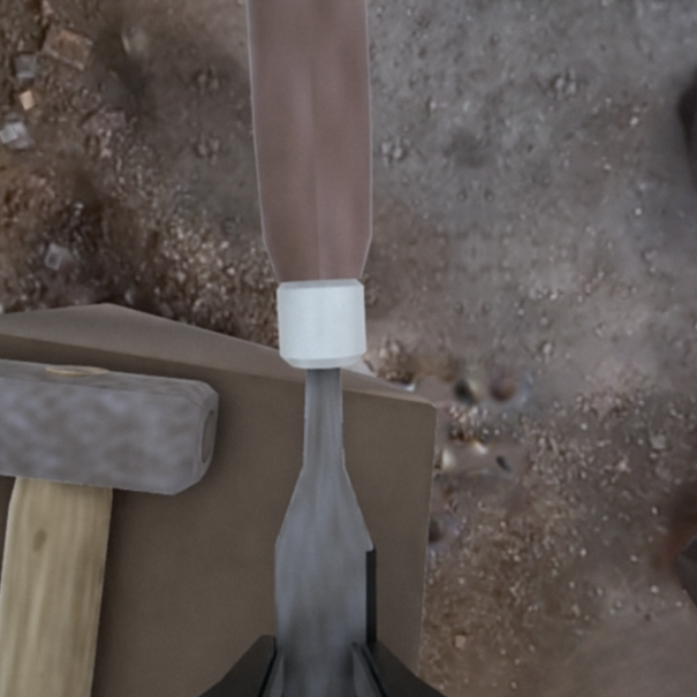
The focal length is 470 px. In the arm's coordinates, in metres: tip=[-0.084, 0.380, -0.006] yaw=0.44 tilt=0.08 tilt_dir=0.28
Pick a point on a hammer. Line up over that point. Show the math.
Hammer: at (63, 471)
Spot straight below the gripper: (304, 546)
Error right in the image ~ -0.082 m
Error up in the image ~ 0.039 m
Image right, in the arm's axes = (cos(yaw), sin(yaw)) = (cos(0.44), sin(0.44)) = (0.905, 0.426)
Image up, in the arm's axes = (-sin(yaw), cos(yaw)) = (-0.426, 0.905)
Move = error right * image right + error up * image up = -0.082 * (0.905, 0.426) + 0.039 * (-0.426, 0.905) = (-0.091, 0.000) m
Target = tip + move = (-0.084, 0.380) + (-0.091, 0.000) = (-0.175, 0.380) m
Length of the move = sqrt((-0.091)**2 + 0.000**2) = 0.091 m
Lined up before moving (within 0.02 m)? 0.091 >= 0.02, so no
